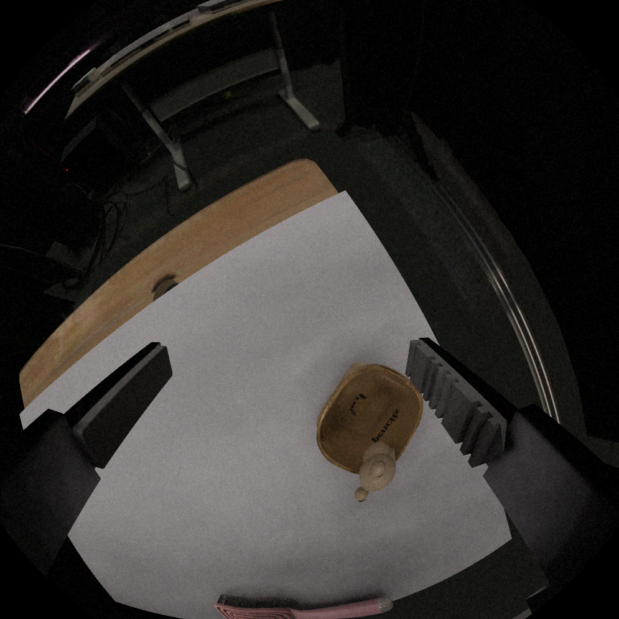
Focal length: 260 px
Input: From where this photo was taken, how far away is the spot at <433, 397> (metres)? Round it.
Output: approximately 0.06 m
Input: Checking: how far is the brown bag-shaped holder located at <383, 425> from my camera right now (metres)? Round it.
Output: approximately 0.20 m
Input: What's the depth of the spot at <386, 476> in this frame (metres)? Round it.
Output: approximately 0.13 m
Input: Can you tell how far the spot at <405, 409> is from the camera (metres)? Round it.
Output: approximately 0.18 m
